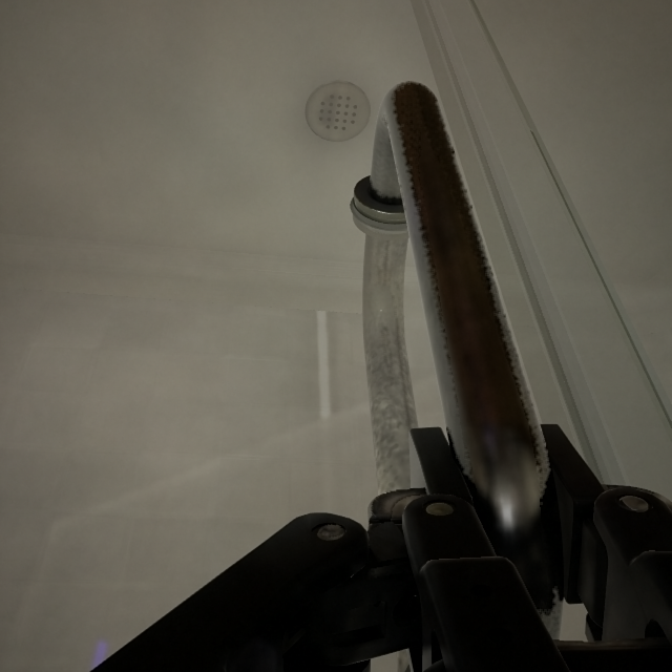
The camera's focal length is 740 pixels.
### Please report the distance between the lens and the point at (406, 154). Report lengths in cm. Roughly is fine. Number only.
22

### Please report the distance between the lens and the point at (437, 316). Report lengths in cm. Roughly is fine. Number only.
17

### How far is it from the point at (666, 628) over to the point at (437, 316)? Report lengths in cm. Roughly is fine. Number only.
9

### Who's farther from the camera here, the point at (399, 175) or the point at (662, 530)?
point at (399, 175)

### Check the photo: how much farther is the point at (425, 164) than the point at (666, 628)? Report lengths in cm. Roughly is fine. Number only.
12

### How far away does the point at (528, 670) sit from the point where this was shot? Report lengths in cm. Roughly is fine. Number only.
8

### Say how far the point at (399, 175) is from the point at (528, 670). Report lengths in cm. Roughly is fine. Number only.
17

